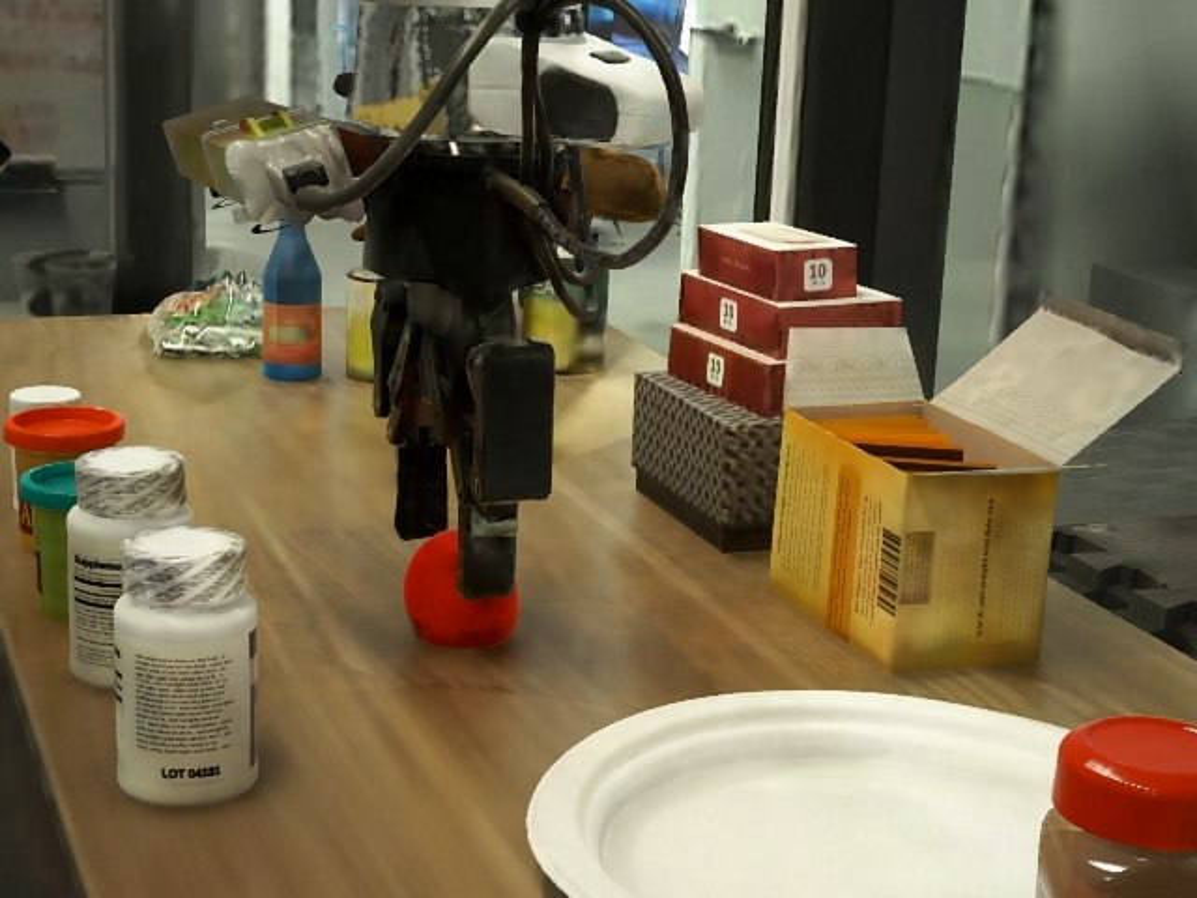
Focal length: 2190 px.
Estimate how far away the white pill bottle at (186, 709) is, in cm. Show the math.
Real size ~ 6.5 cm
Endpoints: (185, 609), (188, 806)
Apparent size = sqrt((188 - 185)**2 + (806 - 609)**2) = 197 px
Distance from the camera = focal length * real size / apparent size = 2190 * 6.5 / 197 = 72.3 cm
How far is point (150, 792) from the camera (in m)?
0.70
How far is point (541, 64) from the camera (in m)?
0.77
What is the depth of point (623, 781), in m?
0.71
